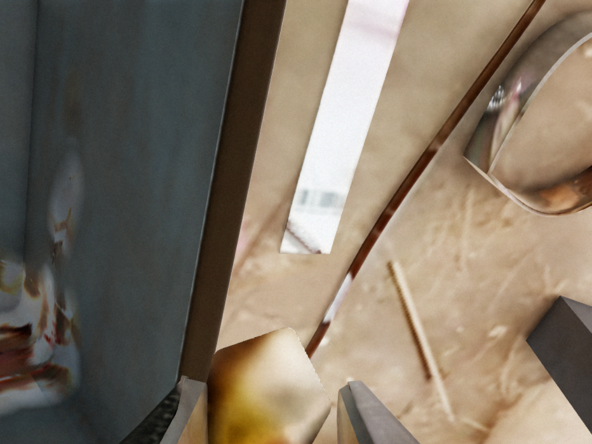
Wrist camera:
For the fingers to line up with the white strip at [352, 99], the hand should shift 2 inches right.
